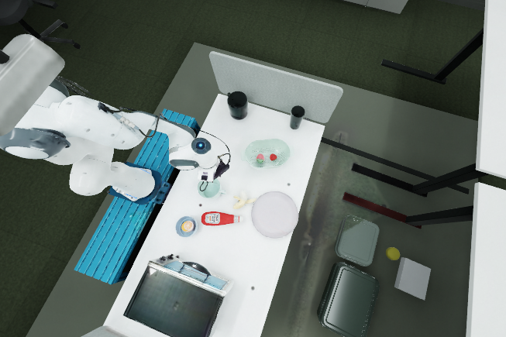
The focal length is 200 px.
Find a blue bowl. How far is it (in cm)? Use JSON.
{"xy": [178, 232], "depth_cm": 112.1}
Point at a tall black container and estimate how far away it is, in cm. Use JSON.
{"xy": [297, 109], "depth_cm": 124.7}
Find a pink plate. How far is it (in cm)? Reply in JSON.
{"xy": [266, 216], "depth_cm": 117.6}
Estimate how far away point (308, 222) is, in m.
1.742
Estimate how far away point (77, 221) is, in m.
1.731
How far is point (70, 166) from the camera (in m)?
1.868
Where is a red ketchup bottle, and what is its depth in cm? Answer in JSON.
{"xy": [206, 218], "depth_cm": 110.4}
